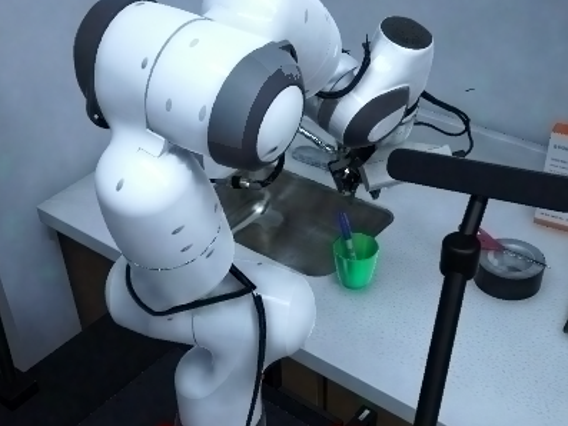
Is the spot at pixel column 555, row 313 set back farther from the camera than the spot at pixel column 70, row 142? no
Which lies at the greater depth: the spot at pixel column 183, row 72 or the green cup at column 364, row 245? green cup at column 364, row 245
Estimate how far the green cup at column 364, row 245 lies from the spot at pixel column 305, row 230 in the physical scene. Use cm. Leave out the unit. 36
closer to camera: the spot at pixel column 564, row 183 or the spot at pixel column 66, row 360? spot at pixel column 564, row 183
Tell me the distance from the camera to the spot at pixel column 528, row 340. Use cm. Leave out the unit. 132
